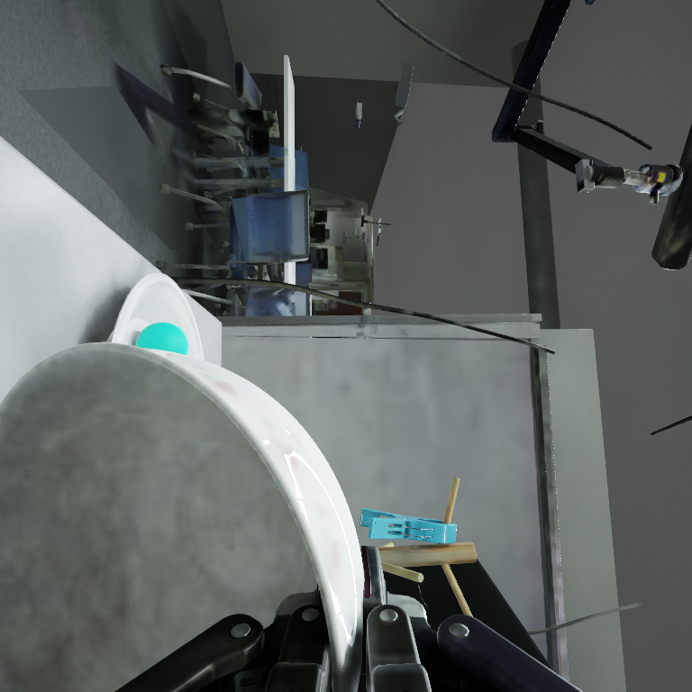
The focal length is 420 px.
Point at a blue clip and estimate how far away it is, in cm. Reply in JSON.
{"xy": [376, 526], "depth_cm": 48.7}
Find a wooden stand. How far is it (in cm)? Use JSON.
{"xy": [397, 560], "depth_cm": 50.4}
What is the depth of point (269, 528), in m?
0.193
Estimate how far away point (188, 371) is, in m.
0.123
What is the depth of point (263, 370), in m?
1.240
